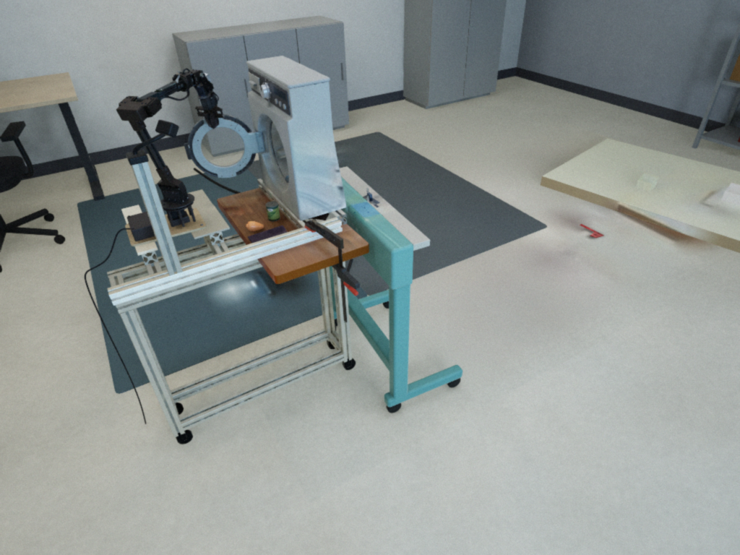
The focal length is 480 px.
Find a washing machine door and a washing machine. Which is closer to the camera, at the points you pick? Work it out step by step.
Washing machine door: at (227, 160), depth ≈ 173.4 cm
Washing machine: at (310, 186), depth ≈ 156.0 cm
Depths: 156.0 < 173.4
Answer: washing machine
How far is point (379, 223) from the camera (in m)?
1.57
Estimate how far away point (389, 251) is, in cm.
145.1
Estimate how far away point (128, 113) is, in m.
1.25
